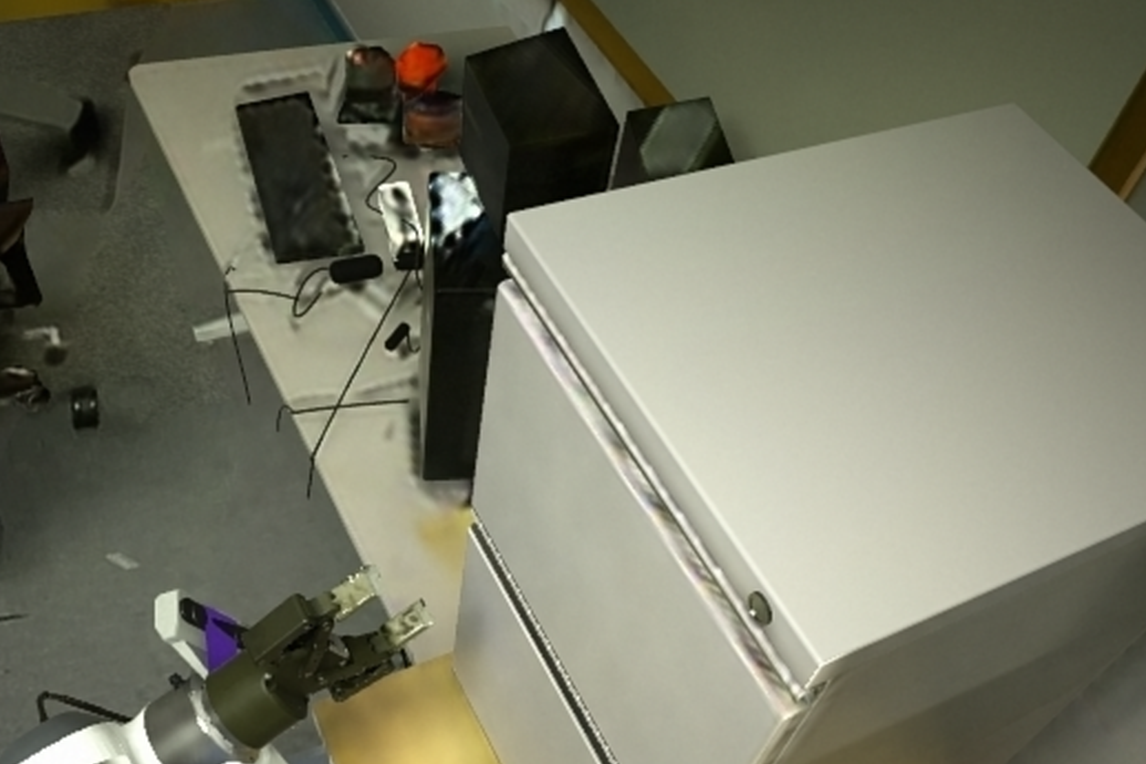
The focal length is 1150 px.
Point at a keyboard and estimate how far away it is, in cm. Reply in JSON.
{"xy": [304, 193], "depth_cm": 198.1}
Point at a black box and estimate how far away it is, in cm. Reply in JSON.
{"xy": [521, 116], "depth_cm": 136.2}
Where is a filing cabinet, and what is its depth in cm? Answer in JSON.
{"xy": [697, 461], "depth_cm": 66.9}
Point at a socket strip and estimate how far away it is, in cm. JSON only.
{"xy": [390, 204], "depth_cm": 197.7}
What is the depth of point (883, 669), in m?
0.67
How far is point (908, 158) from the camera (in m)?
0.88
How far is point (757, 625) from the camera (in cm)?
65.1
